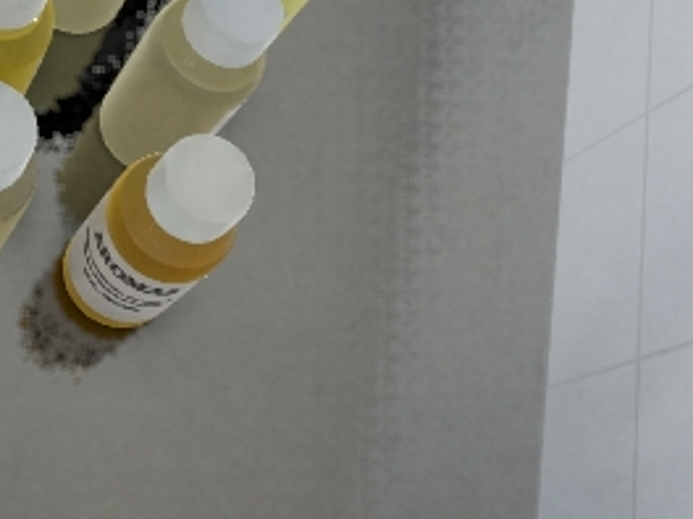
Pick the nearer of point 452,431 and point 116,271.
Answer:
point 116,271
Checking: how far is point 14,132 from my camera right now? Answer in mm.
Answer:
288
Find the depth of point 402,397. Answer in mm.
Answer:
437
